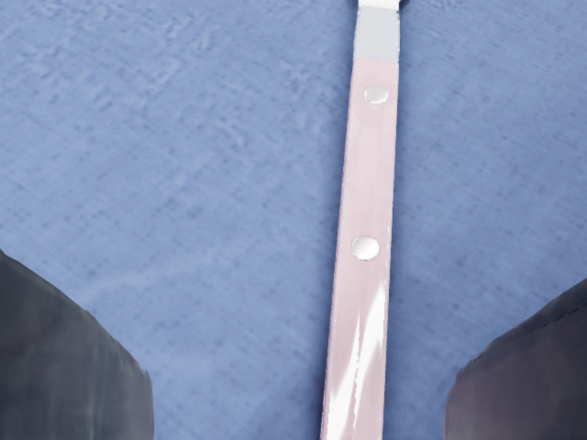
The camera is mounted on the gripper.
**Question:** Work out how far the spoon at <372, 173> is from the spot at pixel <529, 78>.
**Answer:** 67 mm

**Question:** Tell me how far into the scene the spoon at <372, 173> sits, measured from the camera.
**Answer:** 181 mm

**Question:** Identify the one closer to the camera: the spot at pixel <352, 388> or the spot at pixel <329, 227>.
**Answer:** the spot at pixel <352, 388>

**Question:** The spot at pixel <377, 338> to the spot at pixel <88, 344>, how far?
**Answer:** 94 mm

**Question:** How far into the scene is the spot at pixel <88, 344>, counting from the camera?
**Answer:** 72 mm

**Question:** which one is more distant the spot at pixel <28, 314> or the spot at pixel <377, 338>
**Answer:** the spot at pixel <377, 338>

